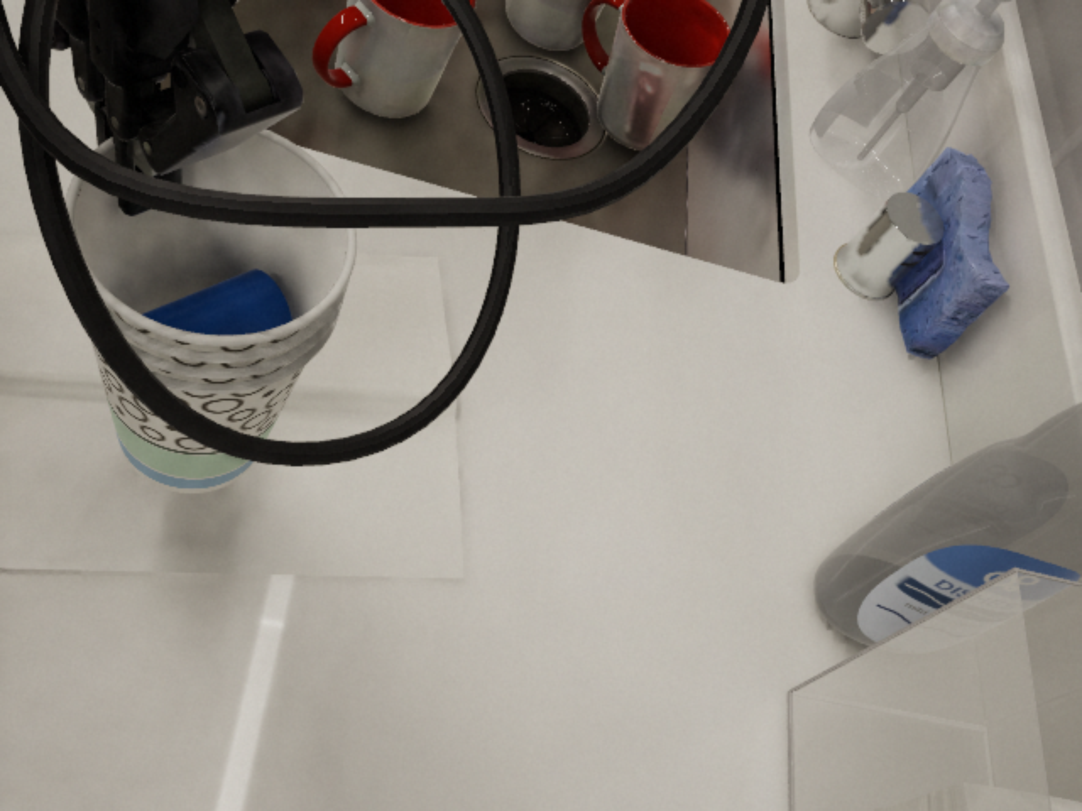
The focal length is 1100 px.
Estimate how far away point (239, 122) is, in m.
0.289
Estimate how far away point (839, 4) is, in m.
0.805
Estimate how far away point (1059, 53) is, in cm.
66.8
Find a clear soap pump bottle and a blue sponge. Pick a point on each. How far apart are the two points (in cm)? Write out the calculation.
Clear soap pump bottle: pixel (912, 112), depth ≈ 68.3 cm
Blue sponge: pixel (934, 306), depth ≈ 66.0 cm
Gap in the image plane ≈ 12.2 cm
Depth gap = 68.3 - 66.0 = 2.3 cm
Straight-line distance = √(gap in the image plane² + depth gap²) = √(12.2² + 2.3²) = 12.4 cm
